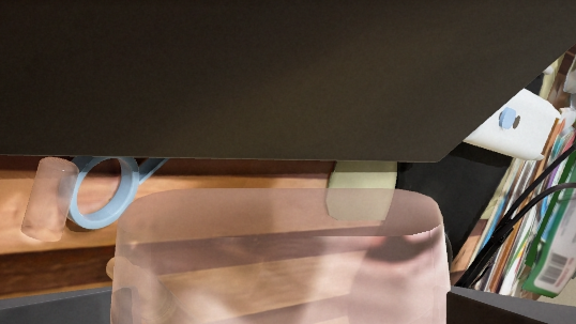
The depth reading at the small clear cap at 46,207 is 230 mm.
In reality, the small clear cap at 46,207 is 11 mm wide.
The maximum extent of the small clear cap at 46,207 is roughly 24 mm.
